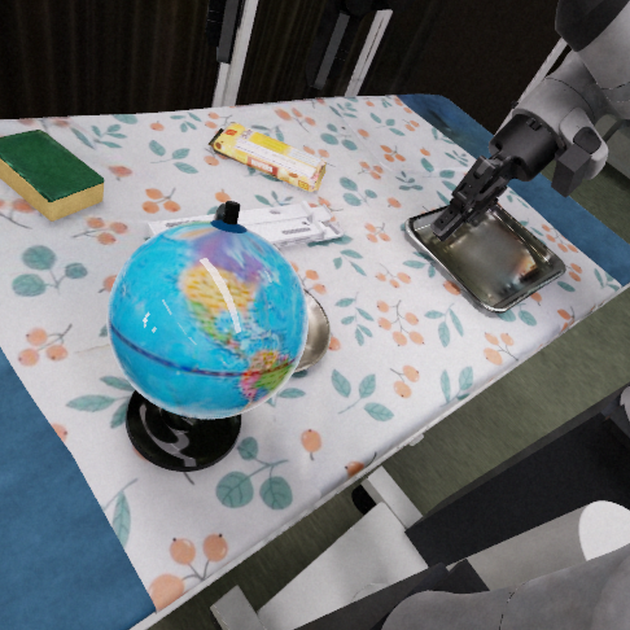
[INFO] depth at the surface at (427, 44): 136.3 cm
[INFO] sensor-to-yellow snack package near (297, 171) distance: 74.8 cm
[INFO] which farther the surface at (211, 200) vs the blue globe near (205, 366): the surface at (211, 200)
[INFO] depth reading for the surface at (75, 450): 41.0 cm
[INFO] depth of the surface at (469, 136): 111.4 cm
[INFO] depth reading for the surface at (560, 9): 51.9 cm
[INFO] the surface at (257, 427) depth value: 48.3 cm
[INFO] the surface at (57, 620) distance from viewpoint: 33.6 cm
